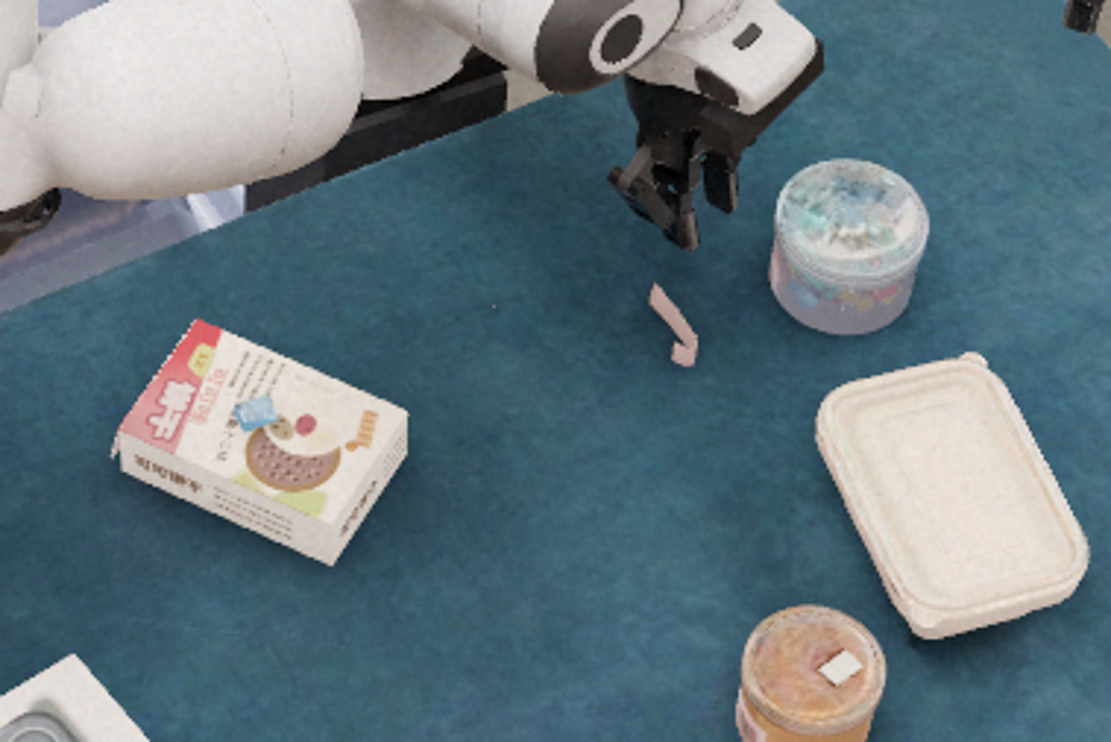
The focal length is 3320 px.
Operator: Find the true width of the cookie box located at (279, 470). Give it in feet. Digits only.
Robot: 0.4
Operator: Check the length of the cookie box located at (279, 470). Give it in feet. Digits only.
Robot: 0.5
